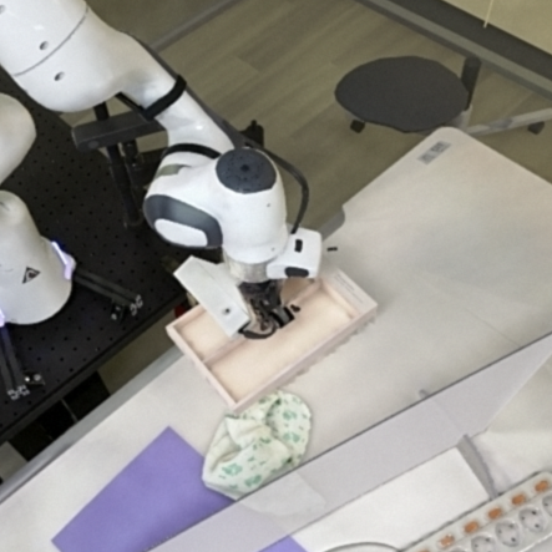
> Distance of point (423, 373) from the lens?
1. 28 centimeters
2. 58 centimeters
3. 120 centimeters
3
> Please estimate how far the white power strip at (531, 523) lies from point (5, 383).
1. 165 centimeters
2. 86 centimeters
2
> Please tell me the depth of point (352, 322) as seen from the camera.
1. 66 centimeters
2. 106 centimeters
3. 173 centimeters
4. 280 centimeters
2
